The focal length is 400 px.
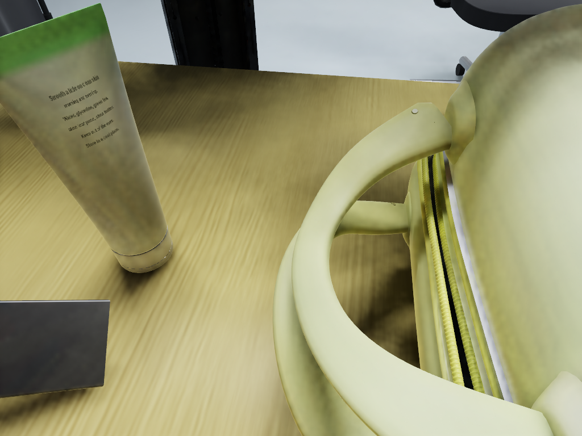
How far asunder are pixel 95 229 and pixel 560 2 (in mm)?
1586

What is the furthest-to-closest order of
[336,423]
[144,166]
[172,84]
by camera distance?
[172,84]
[144,166]
[336,423]

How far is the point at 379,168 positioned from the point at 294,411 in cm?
10.3

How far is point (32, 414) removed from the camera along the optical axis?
0.21 m

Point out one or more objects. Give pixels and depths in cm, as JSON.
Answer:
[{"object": "white tube", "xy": [61, 88], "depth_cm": 17.8}]

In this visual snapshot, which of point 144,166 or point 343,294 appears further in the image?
point 343,294

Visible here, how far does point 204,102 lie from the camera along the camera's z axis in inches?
16.03

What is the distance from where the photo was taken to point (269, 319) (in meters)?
0.24

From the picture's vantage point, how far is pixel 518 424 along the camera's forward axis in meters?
0.09

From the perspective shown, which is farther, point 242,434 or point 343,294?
point 343,294

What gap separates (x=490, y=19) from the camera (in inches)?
49.76

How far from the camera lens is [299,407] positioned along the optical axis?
0.478 ft

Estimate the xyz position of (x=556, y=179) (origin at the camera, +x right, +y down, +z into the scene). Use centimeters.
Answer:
(7.7, -1.1, 11.6)

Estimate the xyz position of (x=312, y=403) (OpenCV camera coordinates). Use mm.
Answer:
(8, 68, 147)

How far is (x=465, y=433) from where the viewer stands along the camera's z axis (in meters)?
0.09

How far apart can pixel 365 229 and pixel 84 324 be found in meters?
0.14

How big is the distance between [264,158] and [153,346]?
179 millimetres

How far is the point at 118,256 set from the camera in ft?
0.83
